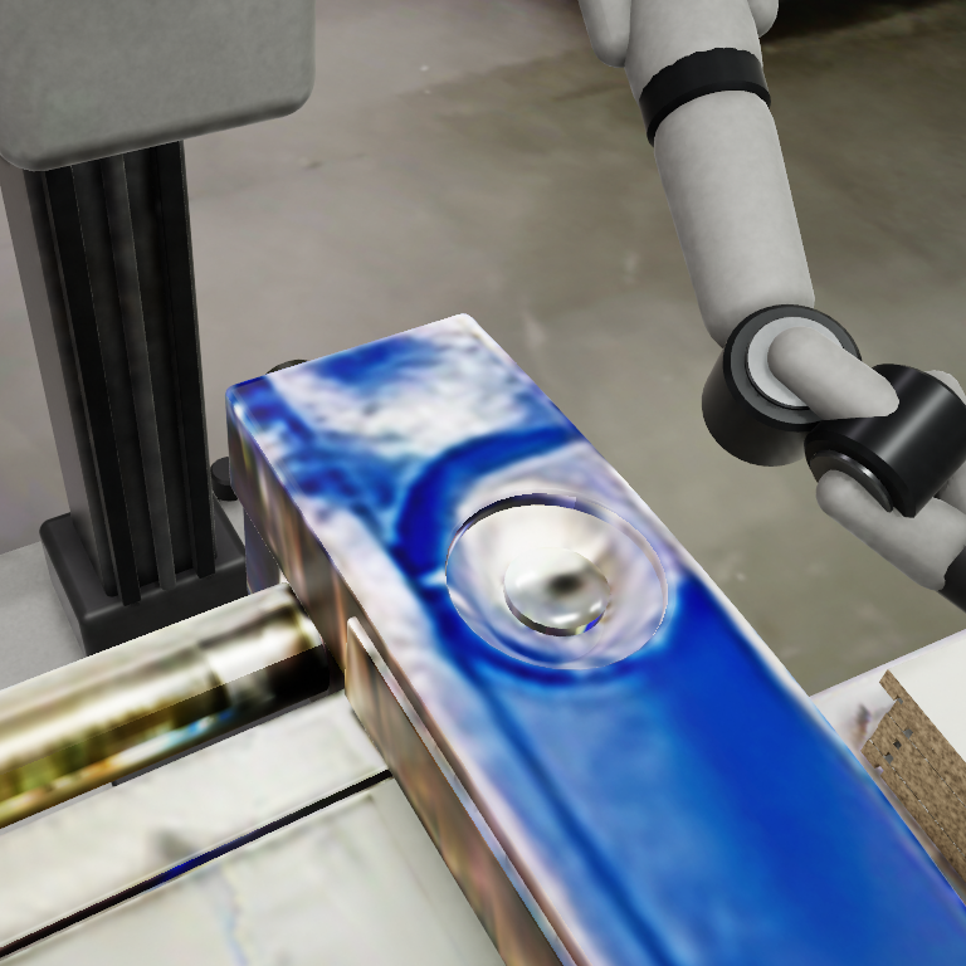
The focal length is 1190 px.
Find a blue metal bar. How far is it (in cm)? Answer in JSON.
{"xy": [468, 536], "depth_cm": 27.1}
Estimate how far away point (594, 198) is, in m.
1.958
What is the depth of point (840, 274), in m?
1.853
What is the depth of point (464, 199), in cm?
193.4
